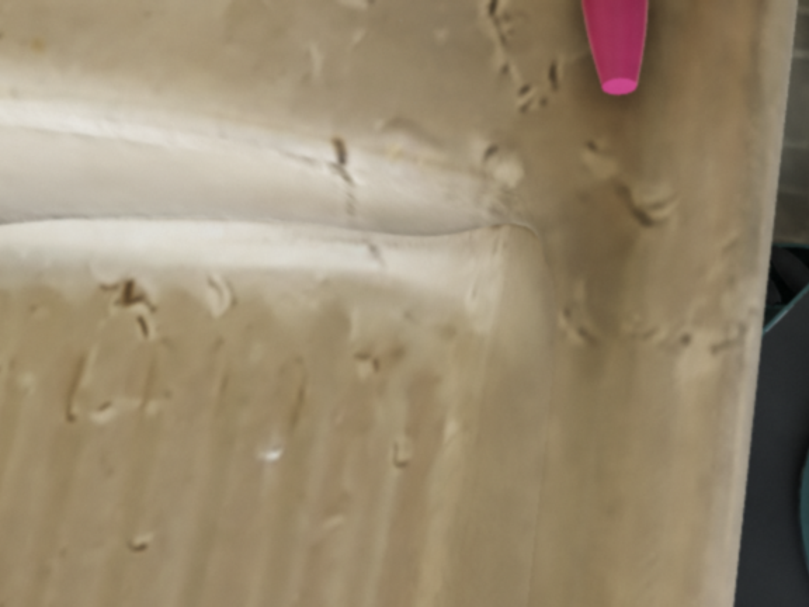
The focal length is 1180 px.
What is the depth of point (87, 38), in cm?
26.3
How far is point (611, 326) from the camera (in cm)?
23.8
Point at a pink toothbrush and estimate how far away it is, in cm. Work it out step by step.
Pixel: (620, 52)
Opposite edges: (589, 47), (642, 47)
Apparent span = 642 - 589 = 53 px
True span: about 1.1 cm
Distance = focal length * true span / apparent span = 1180 * 1.1 / 53 = 24.5 cm
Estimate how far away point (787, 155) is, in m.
1.224
